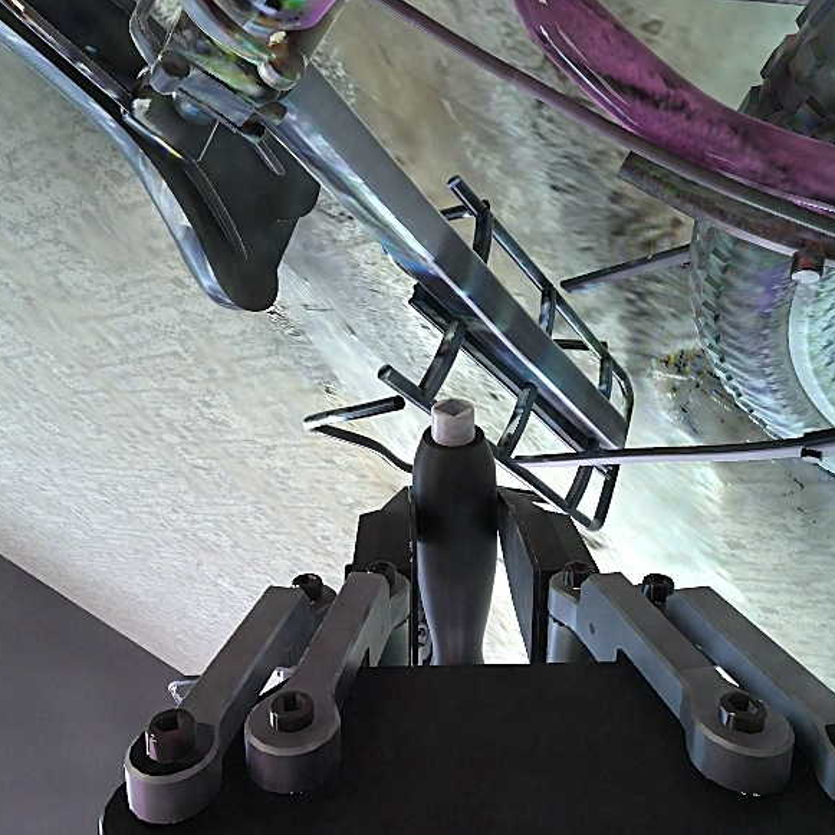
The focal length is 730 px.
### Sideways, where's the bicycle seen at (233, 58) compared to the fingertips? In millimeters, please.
Left by 80mm

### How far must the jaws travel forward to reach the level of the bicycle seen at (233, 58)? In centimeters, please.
About 12.0cm

